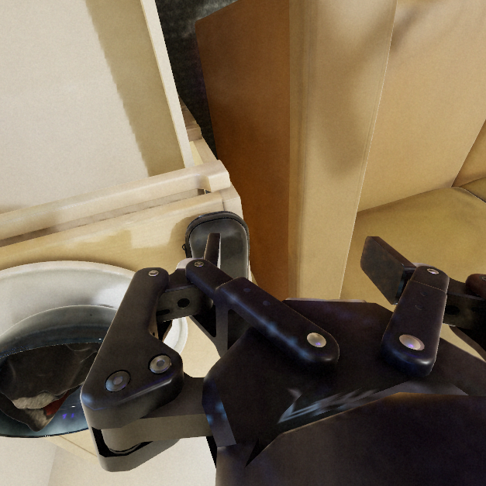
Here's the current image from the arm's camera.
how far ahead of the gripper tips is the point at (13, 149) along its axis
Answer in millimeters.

199 mm.

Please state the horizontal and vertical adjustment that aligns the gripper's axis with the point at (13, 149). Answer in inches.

Left 13.3 in / up 1.4 in.

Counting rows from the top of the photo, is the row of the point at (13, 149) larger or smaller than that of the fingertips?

Smaller.

